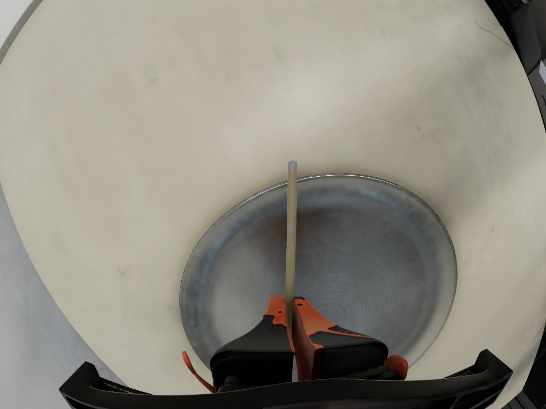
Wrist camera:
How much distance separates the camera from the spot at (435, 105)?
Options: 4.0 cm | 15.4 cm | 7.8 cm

15.4 cm

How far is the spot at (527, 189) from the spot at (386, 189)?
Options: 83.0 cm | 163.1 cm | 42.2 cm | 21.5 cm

21.5 cm

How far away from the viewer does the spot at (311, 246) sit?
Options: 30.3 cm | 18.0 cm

18.0 cm

